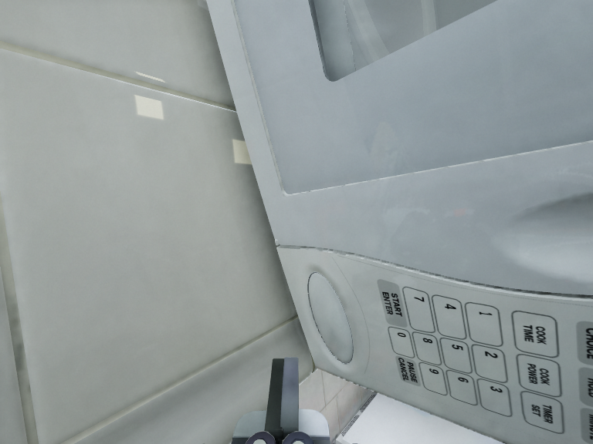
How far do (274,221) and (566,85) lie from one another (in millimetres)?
130

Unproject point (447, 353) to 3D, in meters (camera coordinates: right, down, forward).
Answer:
(0.067, 0.059, 0.117)

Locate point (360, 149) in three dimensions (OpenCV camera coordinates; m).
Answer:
(0.027, -0.031, 0.113)

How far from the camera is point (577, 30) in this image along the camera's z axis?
0.07 m

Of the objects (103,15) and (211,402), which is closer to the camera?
(103,15)

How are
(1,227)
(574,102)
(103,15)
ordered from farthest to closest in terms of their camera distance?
(103,15), (1,227), (574,102)

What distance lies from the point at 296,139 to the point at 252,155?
0.03 meters

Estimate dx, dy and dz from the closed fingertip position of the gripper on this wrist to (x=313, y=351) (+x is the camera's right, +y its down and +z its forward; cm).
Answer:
(1.7, 1.3, 4.8)

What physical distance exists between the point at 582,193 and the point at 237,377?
0.585 ft

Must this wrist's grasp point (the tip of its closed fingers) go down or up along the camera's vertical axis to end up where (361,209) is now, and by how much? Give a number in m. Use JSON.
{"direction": "up", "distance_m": 0.082}

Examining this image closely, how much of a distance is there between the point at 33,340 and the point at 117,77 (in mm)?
115

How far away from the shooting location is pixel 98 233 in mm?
114

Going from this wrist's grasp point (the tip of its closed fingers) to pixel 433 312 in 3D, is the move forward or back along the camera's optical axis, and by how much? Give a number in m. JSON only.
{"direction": "back", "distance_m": 0.020}

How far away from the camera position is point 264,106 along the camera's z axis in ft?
0.46

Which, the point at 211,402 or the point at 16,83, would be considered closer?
the point at 16,83

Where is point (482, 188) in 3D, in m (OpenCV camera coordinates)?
(0.062, -0.011, 0.088)

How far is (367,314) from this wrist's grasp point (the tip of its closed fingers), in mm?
51

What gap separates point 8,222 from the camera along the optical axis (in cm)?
9.5

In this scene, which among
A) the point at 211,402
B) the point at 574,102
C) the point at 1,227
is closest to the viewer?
the point at 574,102

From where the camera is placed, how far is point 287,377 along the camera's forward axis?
119 millimetres

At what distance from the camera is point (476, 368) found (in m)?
0.11

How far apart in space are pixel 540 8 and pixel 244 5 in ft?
0.39

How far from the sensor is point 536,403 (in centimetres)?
10.2

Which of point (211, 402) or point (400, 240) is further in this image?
point (211, 402)

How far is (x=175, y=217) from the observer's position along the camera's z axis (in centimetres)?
13.9

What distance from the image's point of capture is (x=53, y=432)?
0.329ft

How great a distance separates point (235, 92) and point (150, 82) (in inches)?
1.65
